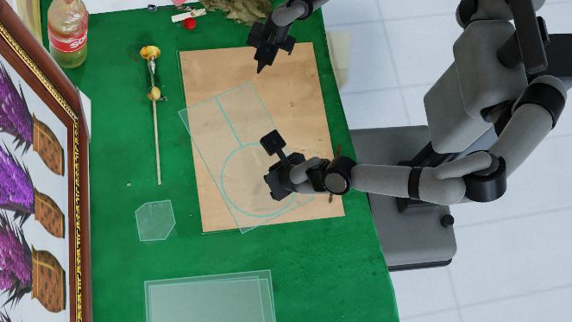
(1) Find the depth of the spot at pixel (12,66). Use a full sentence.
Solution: The scene depth at the spot at pixel (12,66) is 159cm.
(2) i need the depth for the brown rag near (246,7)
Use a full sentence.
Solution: The brown rag near (246,7) has a depth from the camera of 219cm.
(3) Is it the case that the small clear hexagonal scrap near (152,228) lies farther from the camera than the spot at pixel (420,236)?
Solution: No.
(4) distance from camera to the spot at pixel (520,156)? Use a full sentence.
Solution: The camera is separated from the spot at pixel (520,156) by 167cm.
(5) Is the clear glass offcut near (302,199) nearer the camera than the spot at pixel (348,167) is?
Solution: No.
